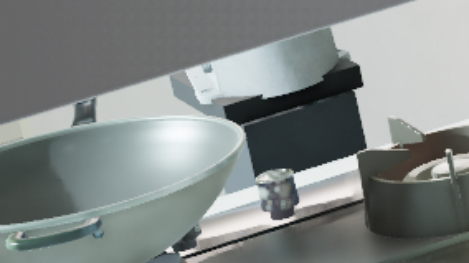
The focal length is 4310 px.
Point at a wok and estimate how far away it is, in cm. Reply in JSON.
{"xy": [111, 172], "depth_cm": 442.1}
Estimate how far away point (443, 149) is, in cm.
451.7
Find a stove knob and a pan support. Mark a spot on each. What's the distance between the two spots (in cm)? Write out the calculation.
Stove knob: at (279, 192), depth ≈ 451.0 cm
Pan support: at (418, 219), depth ≈ 435.4 cm
Offset across the image ≈ 15.4 cm
Depth offset = 451.0 − 435.4 = 15.6 cm
Total distance = √(offset across the image² + depth offset²) = √(15.4² + 15.6²) = 21.9 cm
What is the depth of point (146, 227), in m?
4.15
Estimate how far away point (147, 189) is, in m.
4.40
